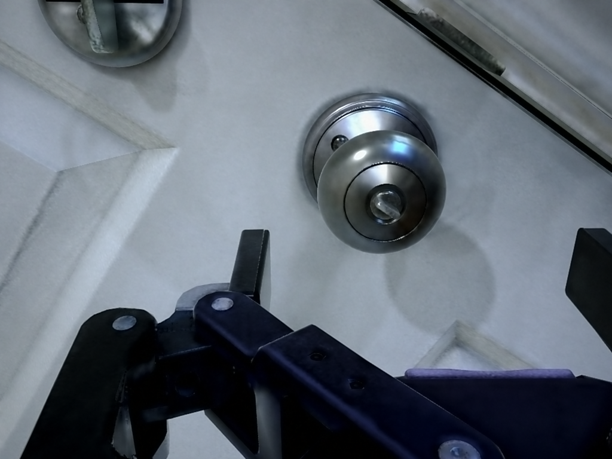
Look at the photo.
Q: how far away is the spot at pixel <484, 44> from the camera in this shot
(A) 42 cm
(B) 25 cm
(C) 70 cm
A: B
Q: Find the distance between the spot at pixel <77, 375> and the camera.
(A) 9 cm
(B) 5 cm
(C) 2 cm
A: A
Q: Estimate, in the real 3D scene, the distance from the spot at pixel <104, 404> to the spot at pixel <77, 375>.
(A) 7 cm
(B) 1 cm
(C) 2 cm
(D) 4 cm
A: B
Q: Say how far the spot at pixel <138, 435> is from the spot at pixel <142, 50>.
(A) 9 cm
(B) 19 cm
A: B
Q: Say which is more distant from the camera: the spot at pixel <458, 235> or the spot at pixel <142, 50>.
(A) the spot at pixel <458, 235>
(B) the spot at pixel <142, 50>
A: A
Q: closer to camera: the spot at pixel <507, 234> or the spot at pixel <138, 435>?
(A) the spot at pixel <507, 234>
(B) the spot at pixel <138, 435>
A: B
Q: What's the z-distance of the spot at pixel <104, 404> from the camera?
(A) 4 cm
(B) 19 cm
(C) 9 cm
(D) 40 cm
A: C
